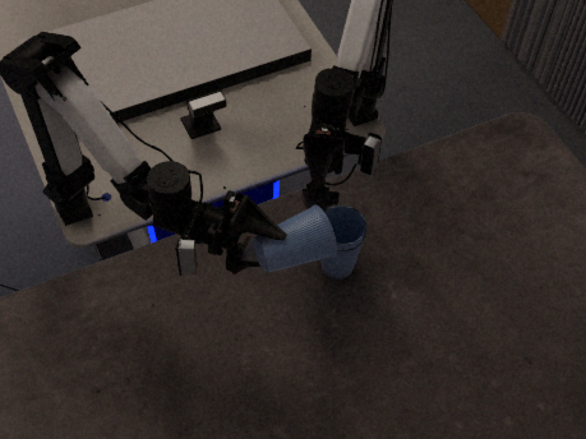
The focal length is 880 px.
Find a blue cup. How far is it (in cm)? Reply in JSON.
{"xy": [310, 235], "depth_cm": 128.0}
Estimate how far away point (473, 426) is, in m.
1.41
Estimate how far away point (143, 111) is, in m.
1.78
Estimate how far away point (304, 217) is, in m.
1.29
